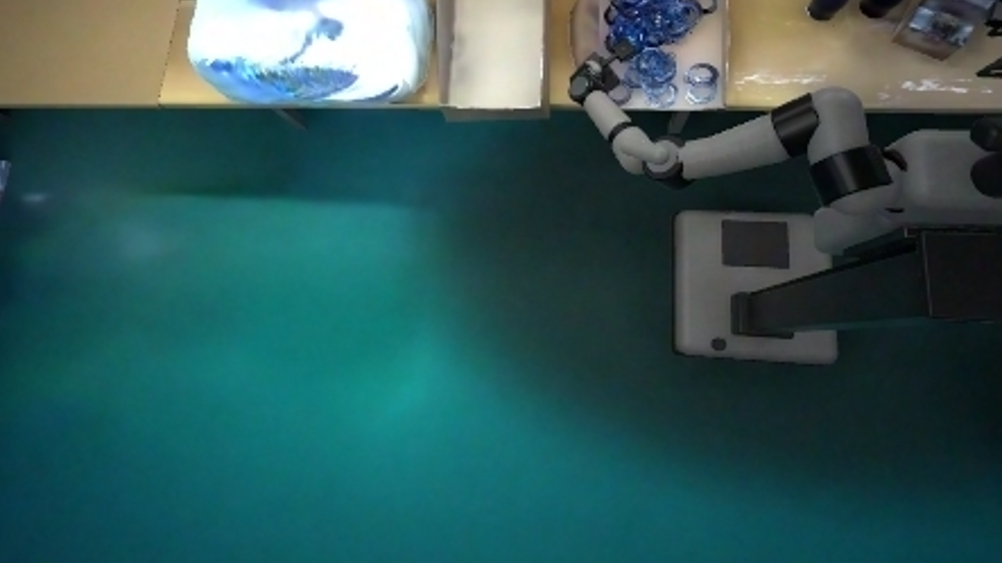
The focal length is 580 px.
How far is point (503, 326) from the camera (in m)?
2.137
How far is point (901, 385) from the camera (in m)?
1.879
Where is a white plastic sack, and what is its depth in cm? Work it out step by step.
Pixel: (292, 44)
Endpoints: (194, 13), (432, 13)
Span in pixels = 432 − 194 = 238 px
Physical span ≈ 60.7 cm
Depth = focal length × physical span / span in pixels = 580 × 60.7 / 238 = 147.9 cm
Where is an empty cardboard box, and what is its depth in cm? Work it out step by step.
Pixel: (476, 50)
Endpoints: (436, 34), (549, 28)
Span in pixels = √((549 − 436)² + (34 − 28)²) = 113 px
Physical span ≈ 29.6 cm
Depth = focal length × physical span / span in pixels = 580 × 29.6 / 113 = 151.9 cm
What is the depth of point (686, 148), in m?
1.010
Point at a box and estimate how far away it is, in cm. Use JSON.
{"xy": [966, 3], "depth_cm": 125.6}
